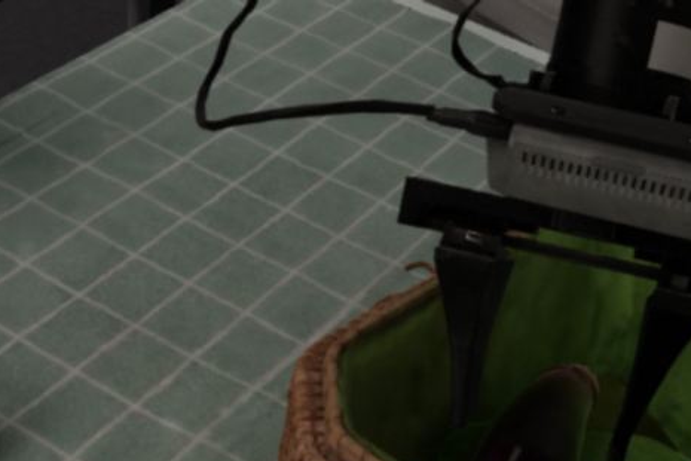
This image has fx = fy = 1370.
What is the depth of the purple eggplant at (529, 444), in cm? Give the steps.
Physical size ≈ 4.0 cm
Edge pixels: (484, 433), (579, 458)
Size in pixels = sqrt((579 - 484)^2 + (458 - 433)^2) = 98 px
Depth = focal length * physical size / size in pixels = 1370 * 4.0 / 98 = 55.9 cm
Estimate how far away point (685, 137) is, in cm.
44.2
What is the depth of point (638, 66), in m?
0.494
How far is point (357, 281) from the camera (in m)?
0.791
